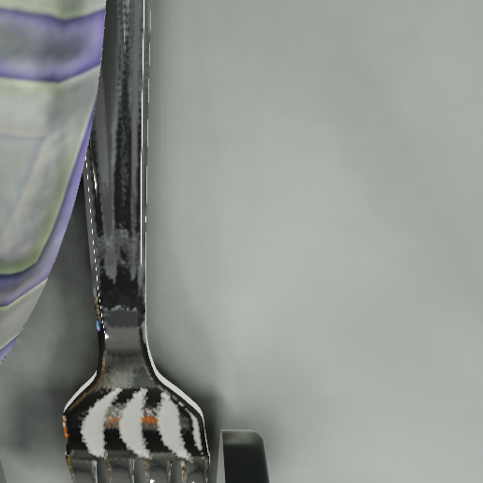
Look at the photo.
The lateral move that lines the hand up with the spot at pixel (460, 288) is 0.05m right.
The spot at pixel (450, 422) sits 0.06m from the gripper's fingertips.
